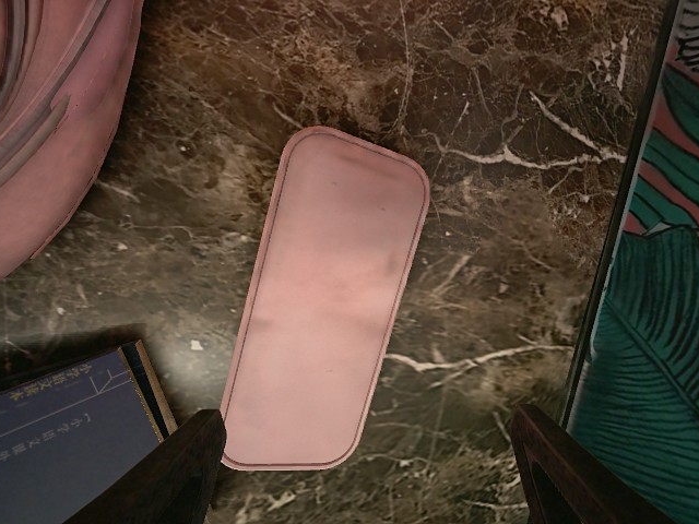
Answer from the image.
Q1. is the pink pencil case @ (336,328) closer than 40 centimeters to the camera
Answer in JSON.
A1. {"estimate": true}

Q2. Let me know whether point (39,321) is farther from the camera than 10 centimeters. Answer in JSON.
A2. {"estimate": true}

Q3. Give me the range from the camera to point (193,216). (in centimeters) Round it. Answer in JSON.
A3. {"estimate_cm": 18}

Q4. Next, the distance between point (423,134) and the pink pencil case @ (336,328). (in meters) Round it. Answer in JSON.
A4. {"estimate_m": 0.14}

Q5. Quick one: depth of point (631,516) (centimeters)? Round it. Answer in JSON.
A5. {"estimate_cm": 5}

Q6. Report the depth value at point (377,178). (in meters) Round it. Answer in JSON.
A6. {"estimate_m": 0.17}

